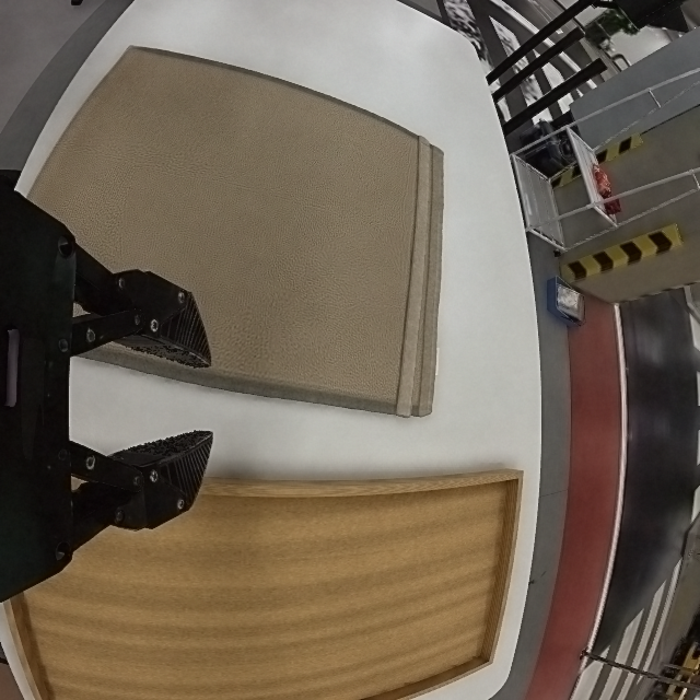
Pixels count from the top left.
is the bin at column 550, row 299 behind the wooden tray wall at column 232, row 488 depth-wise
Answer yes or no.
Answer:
yes
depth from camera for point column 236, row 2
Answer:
approximately 31.5 cm
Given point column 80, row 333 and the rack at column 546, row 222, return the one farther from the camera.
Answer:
the rack at column 546, row 222
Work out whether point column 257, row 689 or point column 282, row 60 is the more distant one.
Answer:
point column 282, row 60
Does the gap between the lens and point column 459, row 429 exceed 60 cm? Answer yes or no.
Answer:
no
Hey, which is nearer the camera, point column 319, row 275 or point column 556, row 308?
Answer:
point column 319, row 275
